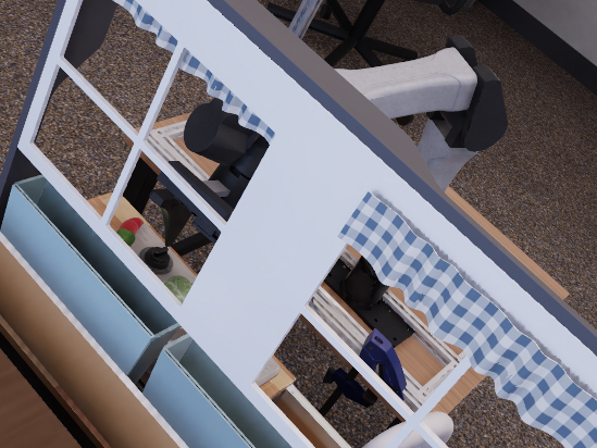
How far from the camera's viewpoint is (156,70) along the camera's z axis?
257.2 centimetres

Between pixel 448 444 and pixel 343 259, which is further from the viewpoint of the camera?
pixel 448 444

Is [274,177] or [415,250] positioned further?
[274,177]

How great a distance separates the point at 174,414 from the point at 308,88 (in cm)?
40.5

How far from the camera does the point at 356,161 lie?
0.701 metres

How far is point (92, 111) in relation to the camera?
7.570 ft

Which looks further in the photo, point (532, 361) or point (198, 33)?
point (198, 33)

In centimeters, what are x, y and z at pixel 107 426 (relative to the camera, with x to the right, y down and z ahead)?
(-21.3, 22.6, 100.2)

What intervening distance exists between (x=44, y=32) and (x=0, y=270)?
1.578 metres

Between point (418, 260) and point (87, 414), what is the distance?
0.505m

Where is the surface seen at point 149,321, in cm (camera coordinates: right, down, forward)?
(-16.4, 10.7, 98.8)

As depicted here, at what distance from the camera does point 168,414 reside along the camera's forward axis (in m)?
0.942

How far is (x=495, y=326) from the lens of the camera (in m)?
0.661

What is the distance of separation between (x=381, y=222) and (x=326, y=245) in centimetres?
6.5

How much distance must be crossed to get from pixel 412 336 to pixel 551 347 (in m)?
0.737

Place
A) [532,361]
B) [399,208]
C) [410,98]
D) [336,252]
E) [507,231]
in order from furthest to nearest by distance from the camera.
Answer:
[507,231] > [410,98] > [336,252] > [399,208] > [532,361]

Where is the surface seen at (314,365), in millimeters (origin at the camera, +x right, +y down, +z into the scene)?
(37, 317, 2008)

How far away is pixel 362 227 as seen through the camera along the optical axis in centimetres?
70.7

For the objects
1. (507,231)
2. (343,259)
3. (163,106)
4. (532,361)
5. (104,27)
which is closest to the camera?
(532,361)

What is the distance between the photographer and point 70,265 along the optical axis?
0.971m

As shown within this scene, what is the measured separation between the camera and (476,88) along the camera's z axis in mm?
1061

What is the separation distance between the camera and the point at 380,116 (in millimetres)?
709

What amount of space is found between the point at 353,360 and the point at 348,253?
0.665 m
